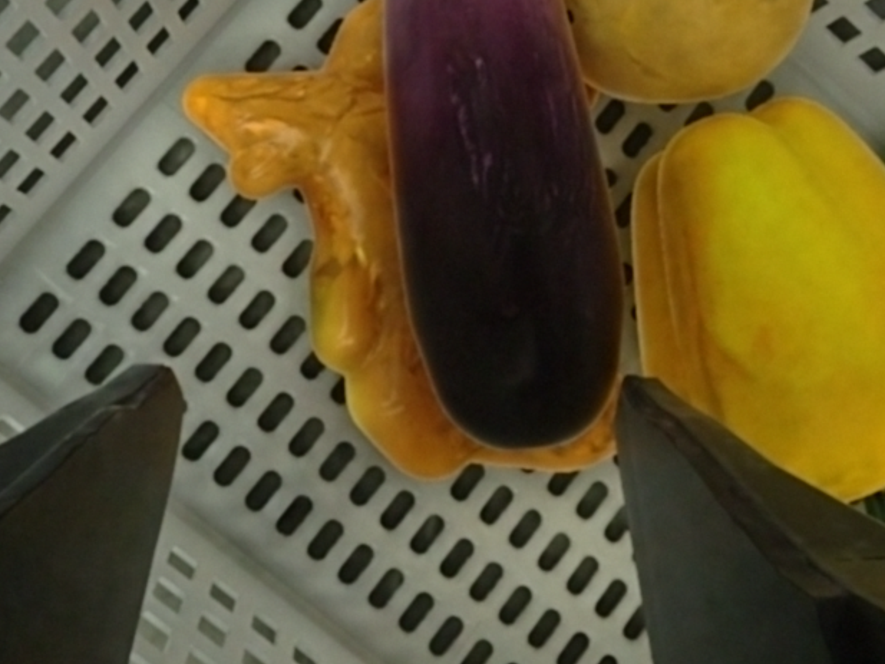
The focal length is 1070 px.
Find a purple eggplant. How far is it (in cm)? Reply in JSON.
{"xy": [518, 136], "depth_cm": 20.4}
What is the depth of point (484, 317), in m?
0.20
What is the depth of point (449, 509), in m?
0.26
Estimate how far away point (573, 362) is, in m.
0.20
